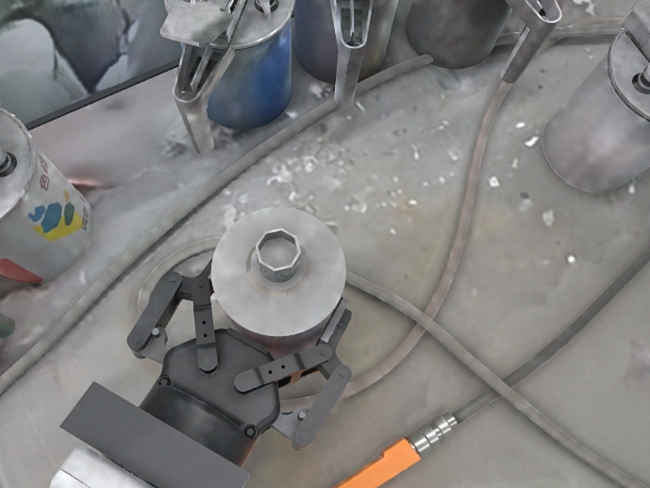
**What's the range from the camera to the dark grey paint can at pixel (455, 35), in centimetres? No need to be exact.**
Its depth is about 56 centimeters.

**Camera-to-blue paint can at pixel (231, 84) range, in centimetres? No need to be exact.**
49 centimeters from the camera.

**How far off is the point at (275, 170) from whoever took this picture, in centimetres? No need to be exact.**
That's 55 centimeters.

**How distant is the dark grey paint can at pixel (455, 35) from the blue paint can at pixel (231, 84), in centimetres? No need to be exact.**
Looks like 25 centimeters.

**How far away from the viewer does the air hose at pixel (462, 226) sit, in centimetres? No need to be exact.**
Estimated at 53 centimeters.

